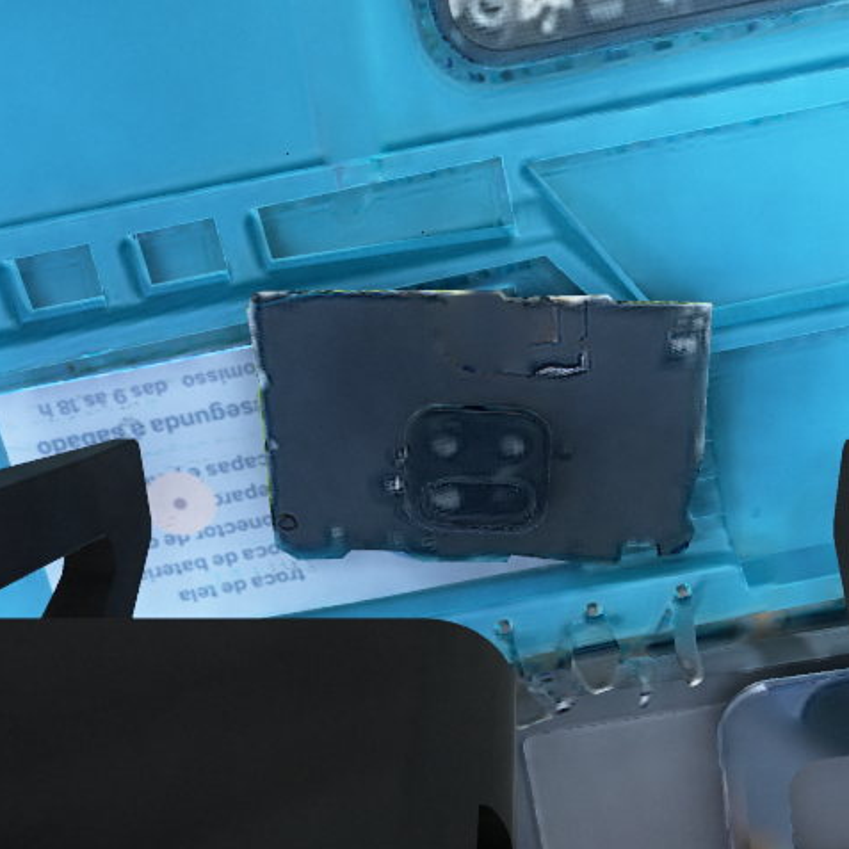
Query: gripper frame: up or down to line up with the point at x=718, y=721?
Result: Down
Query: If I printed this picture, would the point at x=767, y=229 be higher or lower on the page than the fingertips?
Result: Higher
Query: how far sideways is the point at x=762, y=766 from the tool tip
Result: Right 4 cm
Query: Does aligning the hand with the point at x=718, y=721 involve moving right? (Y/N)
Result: Y
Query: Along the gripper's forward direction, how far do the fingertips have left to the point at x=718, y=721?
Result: About 2 cm
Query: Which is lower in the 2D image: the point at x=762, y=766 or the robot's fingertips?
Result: The point at x=762, y=766
